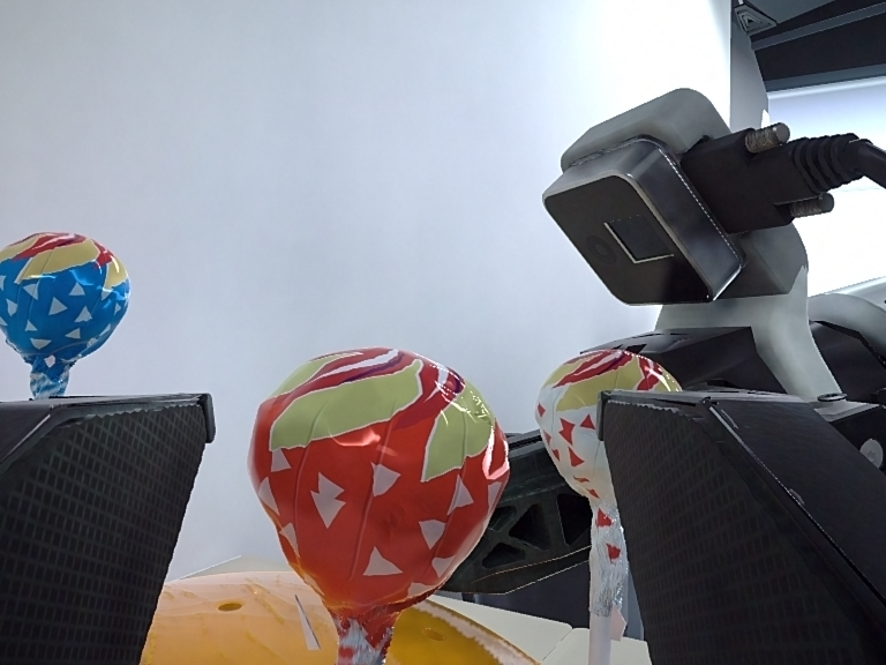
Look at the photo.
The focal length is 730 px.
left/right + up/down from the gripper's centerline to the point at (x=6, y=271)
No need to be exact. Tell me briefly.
0.07 metres to the left and 0.00 metres up.

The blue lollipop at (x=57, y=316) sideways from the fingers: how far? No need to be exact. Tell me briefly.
Just about 0.06 metres to the left.

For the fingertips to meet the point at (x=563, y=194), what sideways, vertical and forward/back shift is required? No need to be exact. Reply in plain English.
0.04 metres to the right, 0.01 metres up and 0.11 metres forward, relative to the hand.

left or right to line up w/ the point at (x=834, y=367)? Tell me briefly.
The point at (x=834, y=367)? right.

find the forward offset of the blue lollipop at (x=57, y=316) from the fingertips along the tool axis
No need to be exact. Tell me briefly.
0.04 metres from the fingertips.

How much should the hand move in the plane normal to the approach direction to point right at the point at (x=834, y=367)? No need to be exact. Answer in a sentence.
Move the gripper 0.10 metres to the right and 0.03 metres down.

